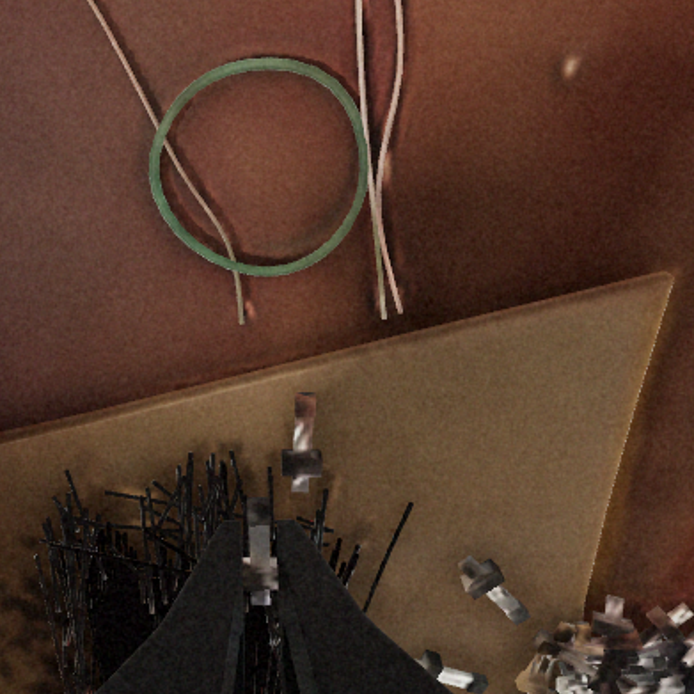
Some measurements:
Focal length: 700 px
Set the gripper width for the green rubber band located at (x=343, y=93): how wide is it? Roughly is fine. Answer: Close to 0.03 meters.
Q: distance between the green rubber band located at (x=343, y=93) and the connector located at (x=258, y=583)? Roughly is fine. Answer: Just about 0.08 meters.
